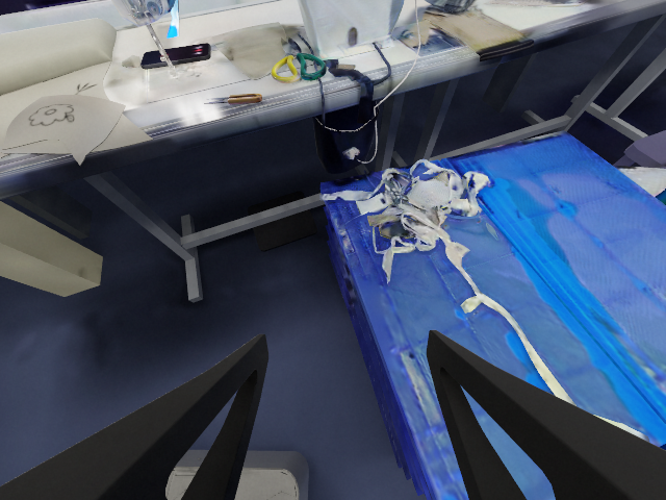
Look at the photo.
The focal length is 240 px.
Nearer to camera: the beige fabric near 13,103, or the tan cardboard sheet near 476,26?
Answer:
the beige fabric
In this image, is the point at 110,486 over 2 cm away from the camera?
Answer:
yes
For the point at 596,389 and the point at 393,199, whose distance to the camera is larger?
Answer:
the point at 393,199
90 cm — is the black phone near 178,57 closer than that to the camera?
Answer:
yes
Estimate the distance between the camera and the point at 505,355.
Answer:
45.2 cm
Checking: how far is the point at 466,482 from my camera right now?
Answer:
7.7 cm
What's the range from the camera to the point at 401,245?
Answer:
57.7 cm
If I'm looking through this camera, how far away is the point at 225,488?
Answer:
7.5 cm
